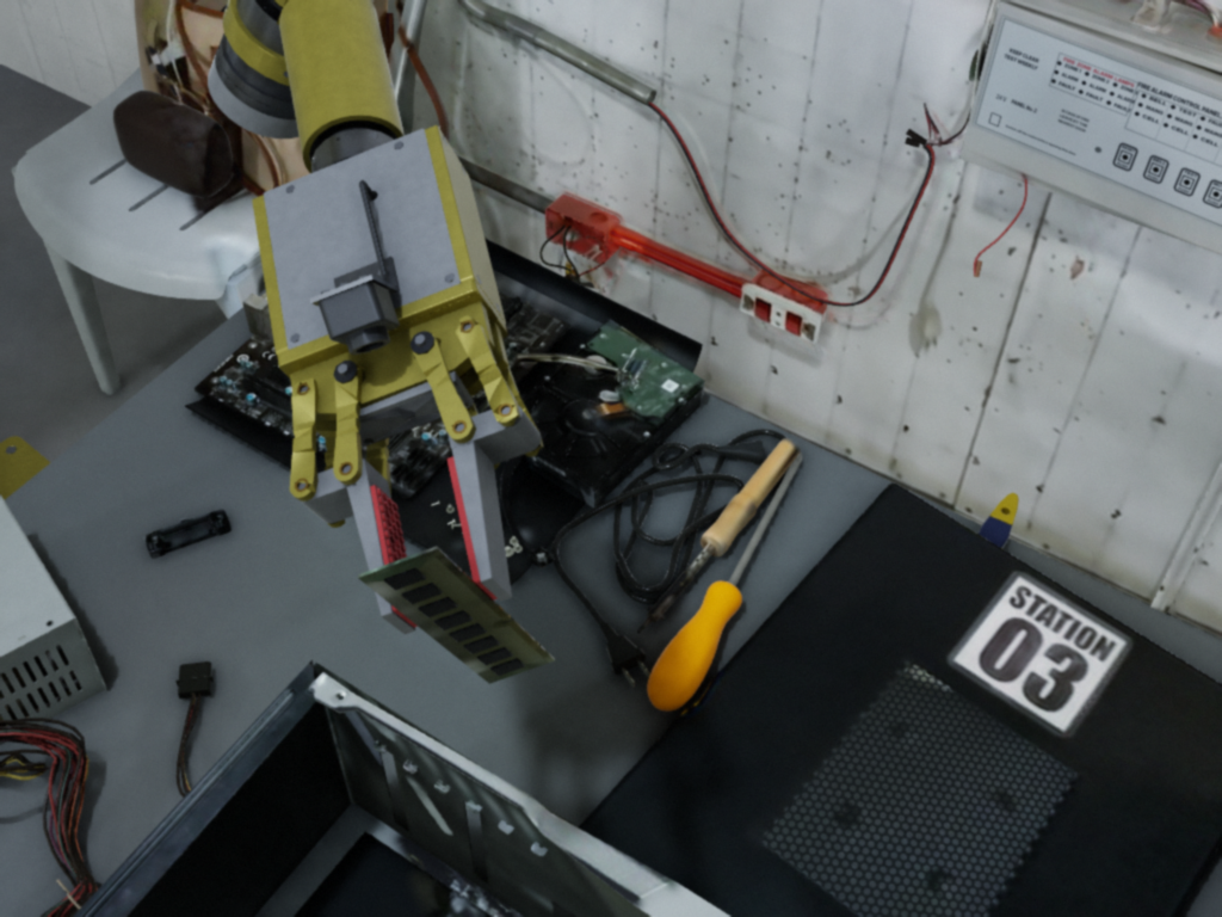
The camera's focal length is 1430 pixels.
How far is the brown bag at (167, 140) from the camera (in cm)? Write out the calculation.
Actual size ≈ 15.5 cm
Edge pixels: (113, 115), (231, 170)
Size in the image = sqrt((231 - 113)^2 + (170 - 115)^2) = 130 px
Distance = focal length * actual size / size in the image = 1430 * 15.5 / 130 = 170.5 cm
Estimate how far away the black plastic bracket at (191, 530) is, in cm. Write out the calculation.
Actual size ≈ 6.0 cm
Edge pixels: (146, 546), (227, 518)
Size in the image = sqrt((227 - 146)^2 + (546 - 518)^2) = 86 px
Distance = focal length * actual size / size in the image = 1430 * 6.0 / 86 = 99.8 cm
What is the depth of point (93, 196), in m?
1.772
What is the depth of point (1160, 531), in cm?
181.7
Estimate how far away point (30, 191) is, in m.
1.781
